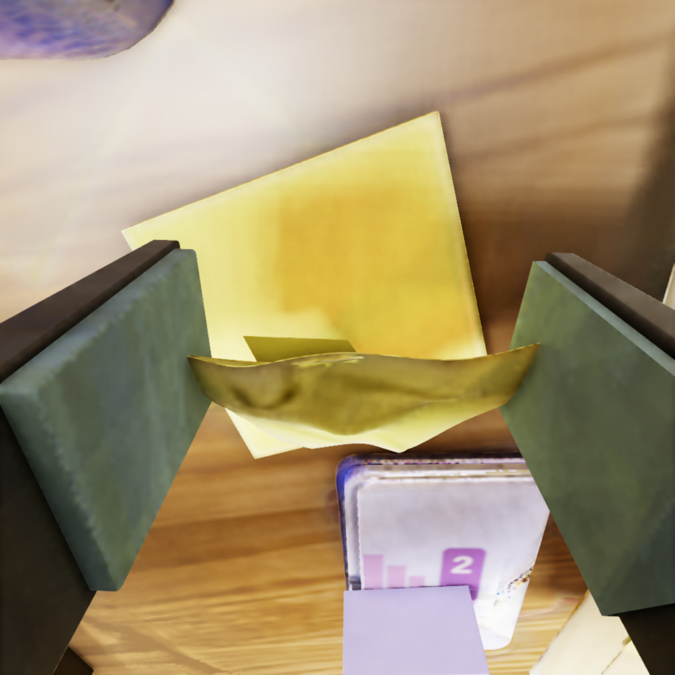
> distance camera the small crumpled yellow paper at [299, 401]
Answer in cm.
7 centimeters, roughly.
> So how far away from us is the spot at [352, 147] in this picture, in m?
Estimated at 0.09 meters.
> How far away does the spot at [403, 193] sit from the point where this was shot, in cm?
The camera is 9 centimeters from the spot at [403, 193].
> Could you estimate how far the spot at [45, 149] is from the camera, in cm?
Estimated at 9 centimeters.
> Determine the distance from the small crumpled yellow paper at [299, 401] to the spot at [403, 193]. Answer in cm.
Just about 5 centimeters.
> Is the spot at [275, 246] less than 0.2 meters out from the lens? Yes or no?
Yes.
